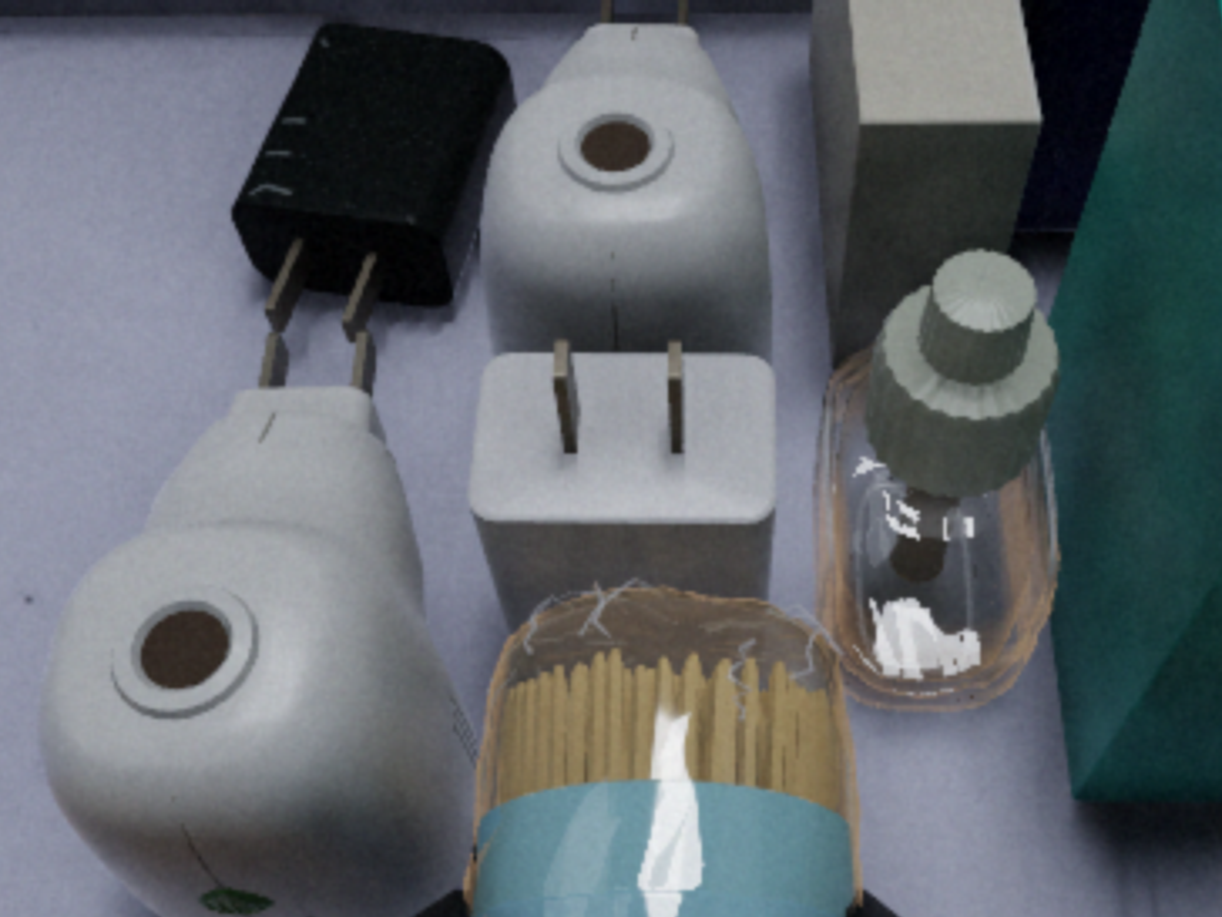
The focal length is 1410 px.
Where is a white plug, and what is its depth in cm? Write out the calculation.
Pixel: (250, 801)
Edge pixels: (37, 715), (425, 615)
Apparent span = √((425 - 37)² + (715 - 615)²) = 401 px
Real span ≈ 4.2 cm
Depth = focal length · real span / apparent span = 1410 · 4.2 / 401 = 14.8 cm
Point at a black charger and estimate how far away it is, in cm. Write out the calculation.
Pixel: (370, 223)
Edge pixels: (332, 292), (413, 34)
Apparent span = √((413 - 332)² + (292 - 34)²) = 270 px
Real span ≈ 4.5 cm
Depth = focal length · real span / apparent span = 1410 · 4.5 / 270 = 23.5 cm
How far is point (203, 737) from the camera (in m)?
0.136
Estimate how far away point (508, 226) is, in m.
0.174
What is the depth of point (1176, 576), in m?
0.145
